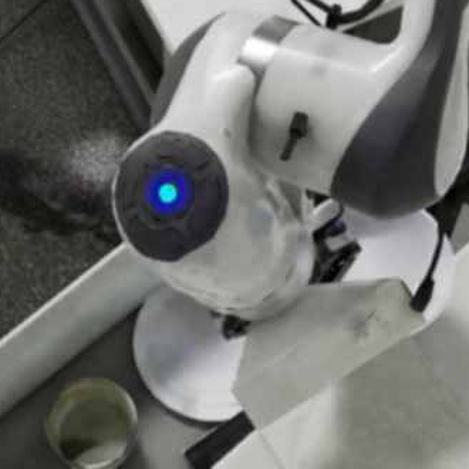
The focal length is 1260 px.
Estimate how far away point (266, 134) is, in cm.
73.5
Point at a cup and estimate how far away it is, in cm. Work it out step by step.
Position in the image: (90, 412)
Edge pixels: (45, 423), (136, 423)
Size in pixels = 136 − 45 = 91 px
True size ≈ 8.8 cm
Depth = focal length × true size ÷ size in pixels = 1260 × 8.8 ÷ 91 = 121.8 cm
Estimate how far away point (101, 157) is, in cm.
214.5
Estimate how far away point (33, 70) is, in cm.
221.0
